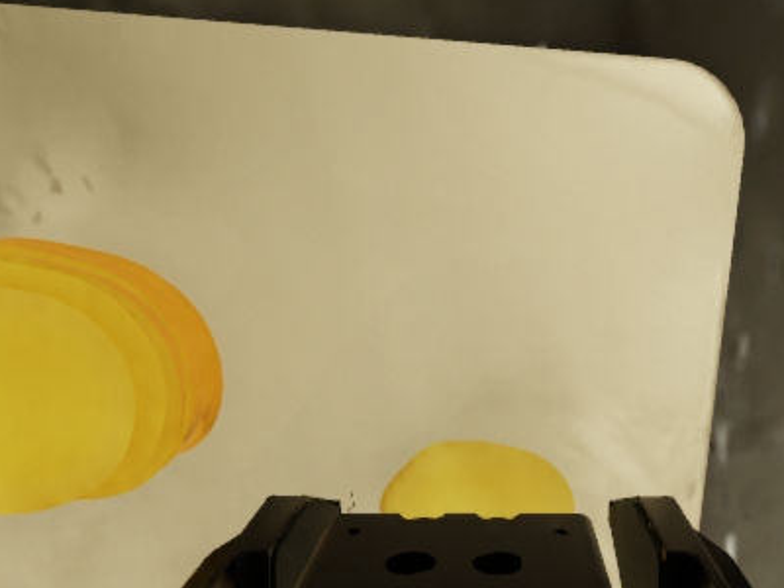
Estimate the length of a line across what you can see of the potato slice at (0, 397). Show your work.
Actual size: about 4.6 cm
Endpoints: (0, 286), (0, 515)
Size in pixels = 515 - 286 = 229 px
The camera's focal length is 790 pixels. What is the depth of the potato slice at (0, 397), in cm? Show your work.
Distance from the camera = focal length * actual size / size in pixels = 790 * 4.6 / 229 = 15.9 cm
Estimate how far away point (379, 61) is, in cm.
18.4
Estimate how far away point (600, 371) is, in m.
0.192
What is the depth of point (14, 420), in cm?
15.6
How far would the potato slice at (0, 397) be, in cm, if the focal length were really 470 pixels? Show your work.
Distance from the camera = focal length * actual size / size in pixels = 470 * 4.6 / 229 = 9.4 cm
